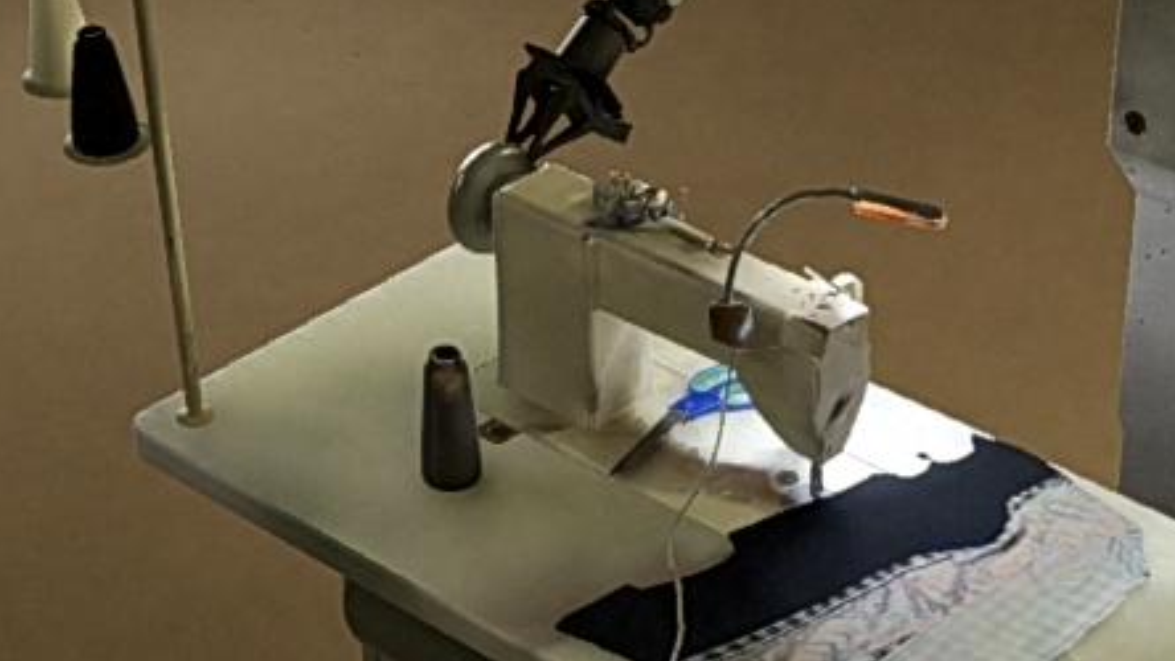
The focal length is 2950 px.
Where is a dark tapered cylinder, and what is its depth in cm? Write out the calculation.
Position in the image: (443, 392)
Edge pixels: (451, 344), (451, 491)
Size in pixels = 491 - 344 = 147 px
Physical size ≈ 14.5 cm
Distance from the camera = focal length * physical size / size in pixels = 2950 * 14.5 / 147 = 291.0 cm
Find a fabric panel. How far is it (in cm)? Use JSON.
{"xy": [824, 601], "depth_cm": 273.1}
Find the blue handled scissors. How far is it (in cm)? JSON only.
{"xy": [668, 421], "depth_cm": 296.4}
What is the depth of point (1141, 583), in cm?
273.2
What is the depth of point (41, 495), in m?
4.310
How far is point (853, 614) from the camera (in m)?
2.713
